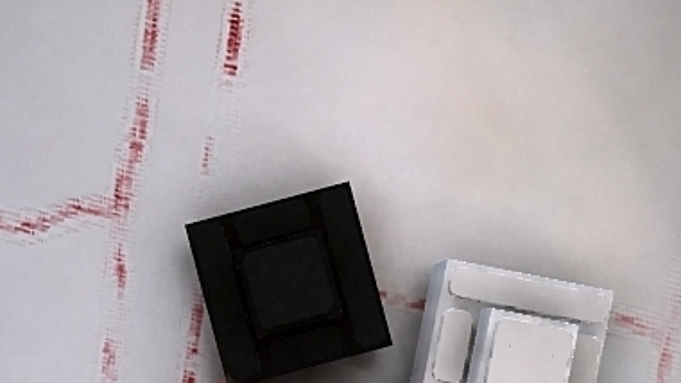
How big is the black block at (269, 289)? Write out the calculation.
Real span: about 3.2 cm
Edge pixels: (206, 307), (370, 263)
Span in pixels = sqrt((370 - 206)^2 + (307 - 263)^2) = 170 px
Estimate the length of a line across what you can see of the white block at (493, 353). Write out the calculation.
Real span: about 3.4 cm
Edge pixels: (419, 339), (596, 374)
Span in pixels = sqrt((596 - 419)^2 + (374 - 339)^2) = 180 px
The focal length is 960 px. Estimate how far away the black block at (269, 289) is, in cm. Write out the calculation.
Depth = focal length * real span / span in pixels = 960 * 3.2 / 170 = 18.1 cm
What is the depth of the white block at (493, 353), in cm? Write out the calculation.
Depth = focal length * real span / span in pixels = 960 * 3.4 / 180 = 18.1 cm
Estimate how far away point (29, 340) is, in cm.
19.9
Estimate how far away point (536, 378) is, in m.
0.17
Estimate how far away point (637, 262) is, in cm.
20.0
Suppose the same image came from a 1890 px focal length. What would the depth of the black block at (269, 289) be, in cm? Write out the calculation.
Depth = focal length * real span / span in pixels = 1890 * 3.2 / 170 = 35.6 cm
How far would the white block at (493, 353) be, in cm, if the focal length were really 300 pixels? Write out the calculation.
Depth = focal length * real span / span in pixels = 300 * 3.4 / 180 = 5.7 cm
